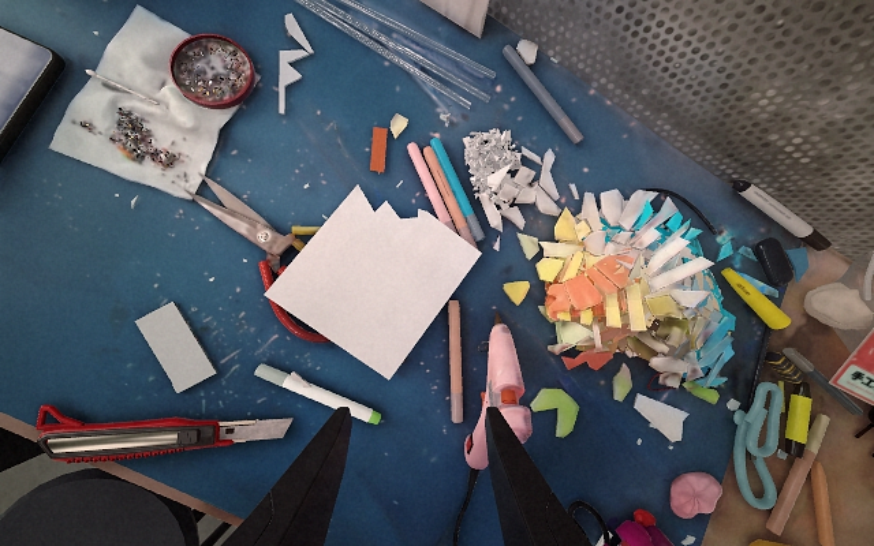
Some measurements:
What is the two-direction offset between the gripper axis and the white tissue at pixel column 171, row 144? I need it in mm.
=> left 247 mm, up 70 mm
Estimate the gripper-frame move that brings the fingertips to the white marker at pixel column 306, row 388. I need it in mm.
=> left 114 mm, down 128 mm, forward 124 mm
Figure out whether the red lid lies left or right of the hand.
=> left
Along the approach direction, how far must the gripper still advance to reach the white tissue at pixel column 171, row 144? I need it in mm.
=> 243 mm
